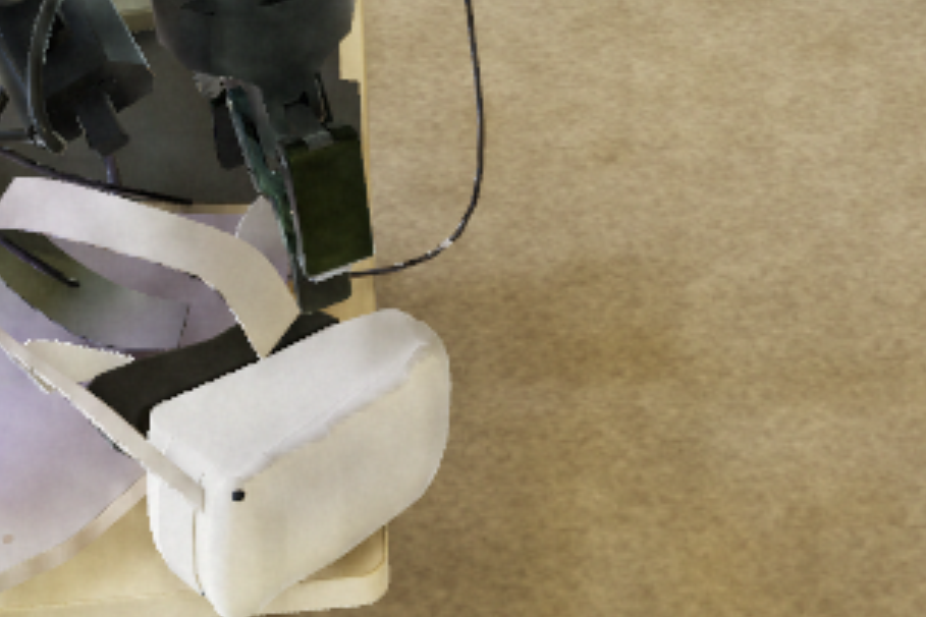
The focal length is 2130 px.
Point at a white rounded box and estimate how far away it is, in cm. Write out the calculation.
Position in the image: (346, 407)
Opposite edges: (96, 189), (369, 534)
Size in the image = sqrt((369 - 96)^2 + (534 - 189)^2) = 440 px
Actual size: about 20.9 cm
Distance = focal length * actual size / size in the image = 2130 * 20.9 / 440 = 101.2 cm
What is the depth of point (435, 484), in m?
2.00
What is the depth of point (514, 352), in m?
2.14
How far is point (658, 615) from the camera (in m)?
1.90
